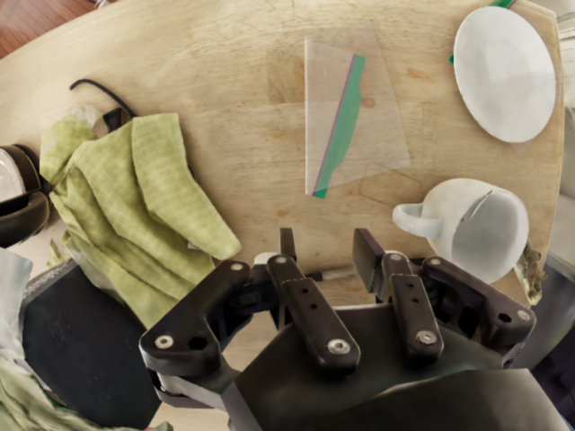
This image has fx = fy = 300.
how far the white dish at (515,101) from the light green cloth at (126,220) -> About 19 inches
how far point (167,298) from the zip bag at (340,71) -> About 13 inches
how far point (383,197) from point (139,59) -> About 13 inches
how far point (462,154) from point (141,215) -> About 15 inches
how far point (503,138) from point (549,137) -> About 4 inches
How far does the camera sit from the white dish at (515,101)? -> About 11 inches
Work out how far the light green cloth at (126,220) is from the camera's viewpoint. -> About 11 inches
What's the depth to point (503,138)? -> About 11 inches
